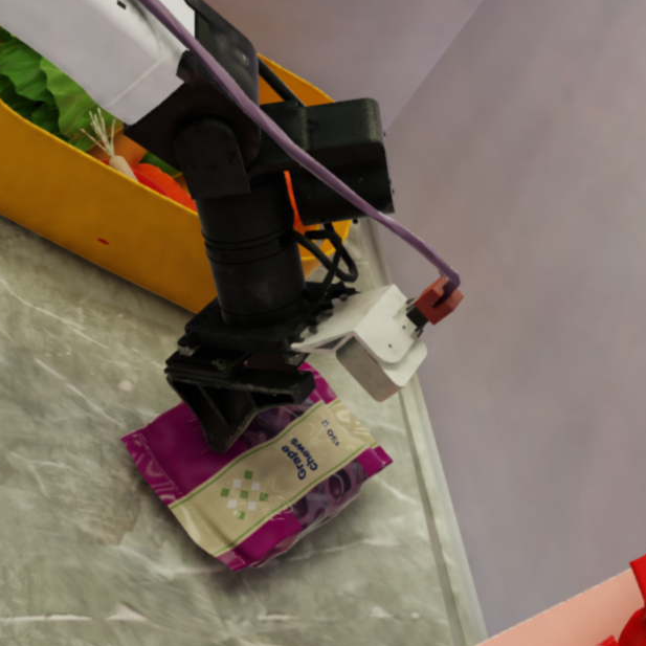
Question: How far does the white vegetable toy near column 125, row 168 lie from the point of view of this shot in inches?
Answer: 32.1 inches

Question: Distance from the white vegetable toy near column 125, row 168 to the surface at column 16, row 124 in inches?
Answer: 3.7 inches

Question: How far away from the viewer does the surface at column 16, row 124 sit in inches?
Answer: 29.6 inches

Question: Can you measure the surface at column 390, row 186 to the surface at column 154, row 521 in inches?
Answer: 11.8 inches

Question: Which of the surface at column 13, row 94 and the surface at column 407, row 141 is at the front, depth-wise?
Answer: the surface at column 13, row 94

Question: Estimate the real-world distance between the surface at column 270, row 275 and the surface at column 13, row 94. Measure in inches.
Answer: 11.4 inches

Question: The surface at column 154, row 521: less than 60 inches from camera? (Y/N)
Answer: Y

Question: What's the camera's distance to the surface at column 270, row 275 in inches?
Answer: 25.5 inches

